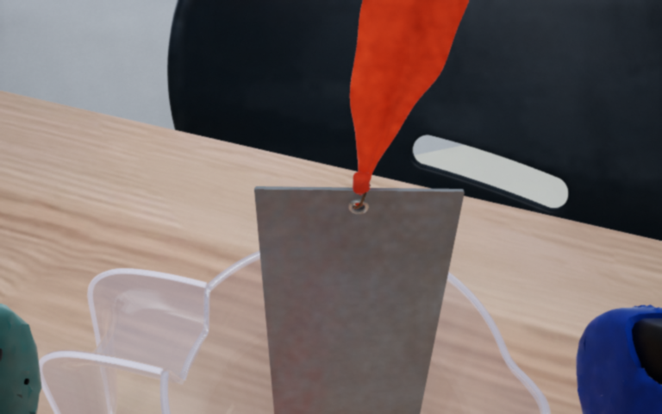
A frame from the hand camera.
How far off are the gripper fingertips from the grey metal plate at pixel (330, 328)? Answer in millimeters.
88 mm.
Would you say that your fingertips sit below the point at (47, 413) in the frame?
No.
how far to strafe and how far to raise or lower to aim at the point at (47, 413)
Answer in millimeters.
Left 106 mm; down 120 mm.
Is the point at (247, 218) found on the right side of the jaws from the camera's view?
No.
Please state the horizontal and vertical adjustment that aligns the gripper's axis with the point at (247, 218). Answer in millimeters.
Left 38 mm; down 76 mm.
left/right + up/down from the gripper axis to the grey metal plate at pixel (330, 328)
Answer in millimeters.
Right 2 mm; down 42 mm.
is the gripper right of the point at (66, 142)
Yes.
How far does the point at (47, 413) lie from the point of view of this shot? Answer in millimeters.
279 mm.
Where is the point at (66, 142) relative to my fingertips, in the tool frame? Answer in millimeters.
Left 138 mm; down 52 mm; forward 290 mm.
